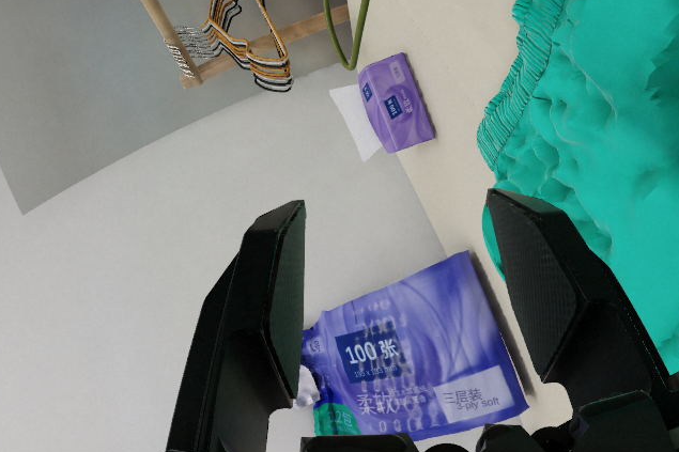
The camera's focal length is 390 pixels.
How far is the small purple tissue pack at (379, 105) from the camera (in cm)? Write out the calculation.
Physical size ≈ 11.7 cm
Edges: (364, 67), (397, 151)
Apparent size = √((397 − 364)² + (151 − 67)²) = 90 px
Distance = focal length × physical size / apparent size = 390 × 11.7 / 90 = 50.7 cm
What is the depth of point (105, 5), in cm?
73.7
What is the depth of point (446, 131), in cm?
45.8
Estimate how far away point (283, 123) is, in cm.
85.3
